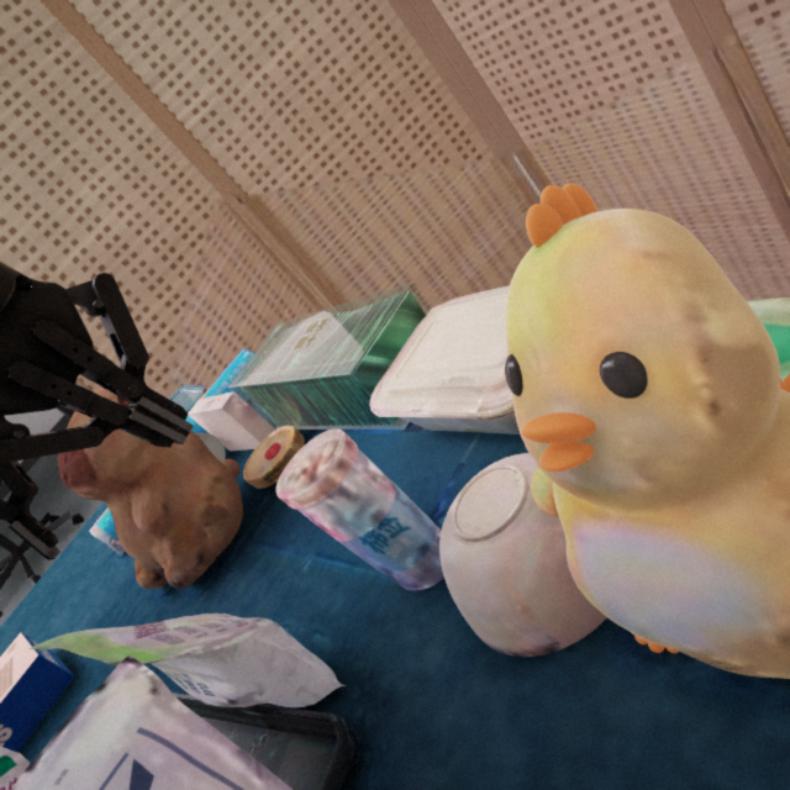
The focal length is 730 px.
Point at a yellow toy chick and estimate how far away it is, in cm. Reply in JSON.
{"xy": [652, 453], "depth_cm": 23.5}
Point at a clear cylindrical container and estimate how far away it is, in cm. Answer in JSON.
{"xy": [367, 527], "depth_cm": 44.0}
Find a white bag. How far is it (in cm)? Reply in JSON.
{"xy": [222, 661], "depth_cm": 41.2}
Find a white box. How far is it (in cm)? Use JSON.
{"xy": [207, 412], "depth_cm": 81.2}
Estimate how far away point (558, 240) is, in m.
0.25
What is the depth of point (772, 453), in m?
0.24
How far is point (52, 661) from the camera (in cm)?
73.2
